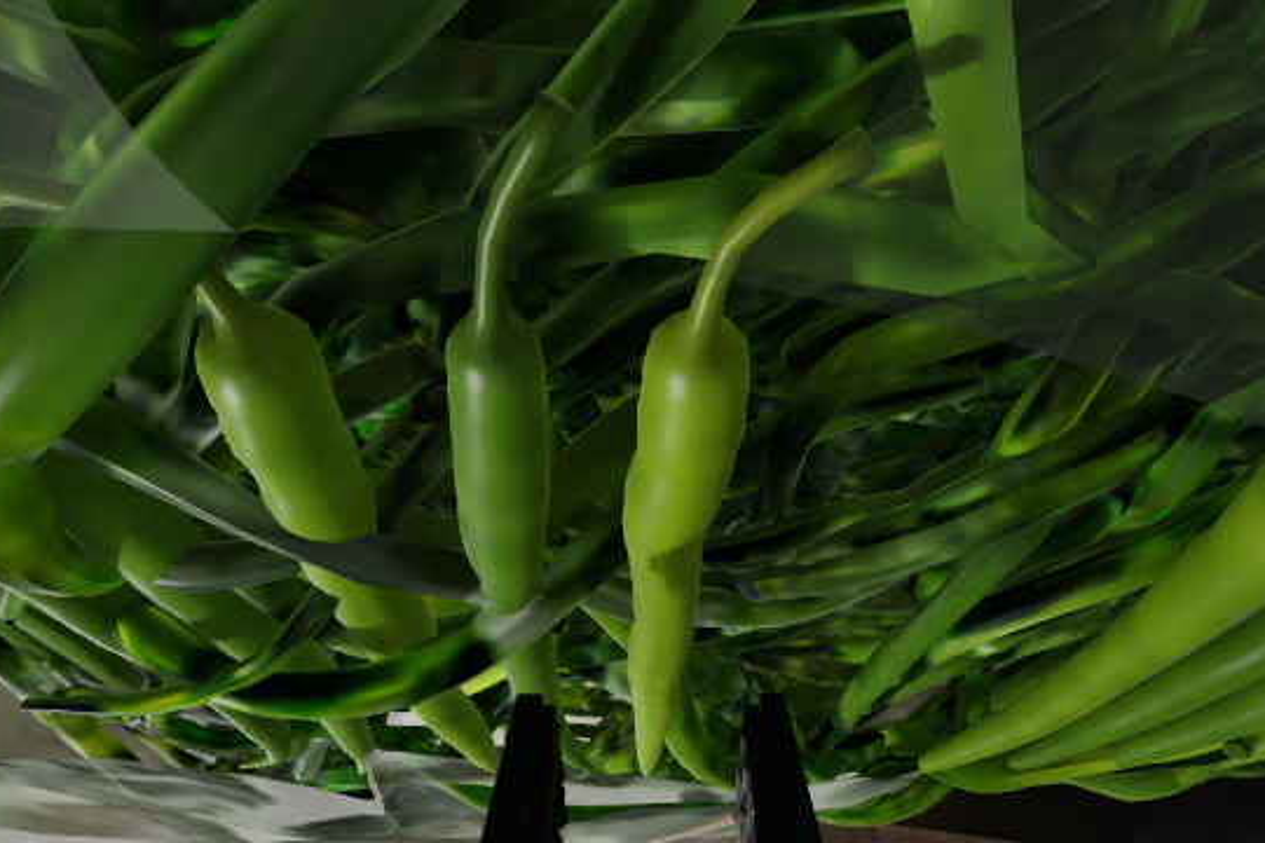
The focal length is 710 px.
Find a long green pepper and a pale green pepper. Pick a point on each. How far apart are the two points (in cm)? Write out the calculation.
Long green pepper: pixel (308, 483), depth ≈ 9.3 cm
Pale green pepper: pixel (678, 439), depth ≈ 8.5 cm
Gap in the image plane ≈ 4.9 cm
Depth gap = 9.3 - 8.5 = 0.8 cm
Total distance = √(gap in the image plane² + depth gap²) = √(4.9² + 0.8²) = 5.0 cm
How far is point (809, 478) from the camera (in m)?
0.18
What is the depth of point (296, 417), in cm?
8.4
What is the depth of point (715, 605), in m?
0.14
